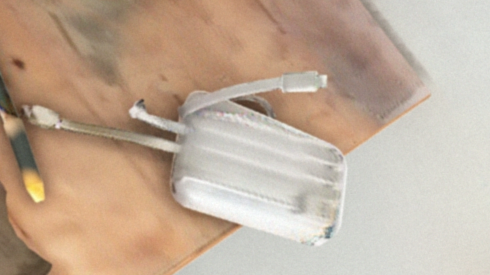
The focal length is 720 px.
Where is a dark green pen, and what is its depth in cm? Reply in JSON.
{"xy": [18, 141], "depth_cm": 36.6}
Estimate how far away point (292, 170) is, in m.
0.397
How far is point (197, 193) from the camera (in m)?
0.379
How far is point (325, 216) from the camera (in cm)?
39.6
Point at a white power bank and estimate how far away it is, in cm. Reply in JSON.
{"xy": [214, 134], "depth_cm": 38.9}
